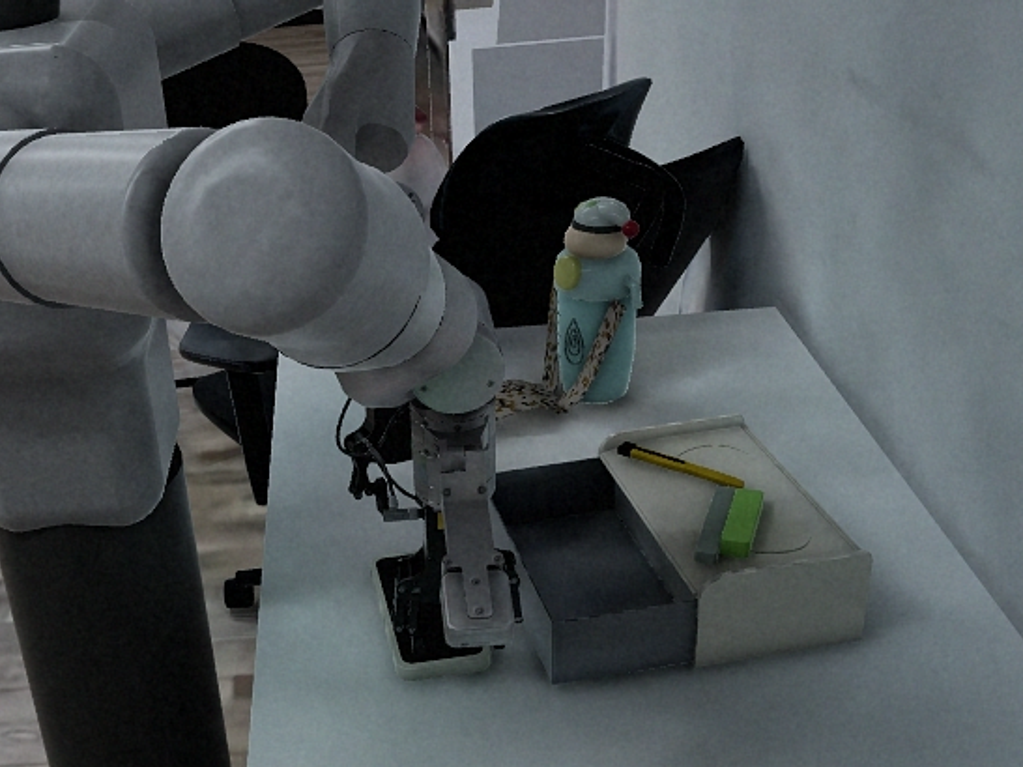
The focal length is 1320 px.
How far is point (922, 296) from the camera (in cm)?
117.4
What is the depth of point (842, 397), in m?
1.388
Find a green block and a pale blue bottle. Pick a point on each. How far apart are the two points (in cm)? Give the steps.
Green block: pixel (724, 532), depth: about 103.2 cm
Pale blue bottle: pixel (605, 367), depth: about 138.6 cm
Offset across the image: about 15.1 cm
Depth offset = 138.6 - 103.2 = 35.4 cm
Total distance = sqrt(offset across the image^2 + depth offset^2) = sqrt(15.1^2 + 35.4^2) = 38.5 cm
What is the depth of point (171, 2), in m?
1.152
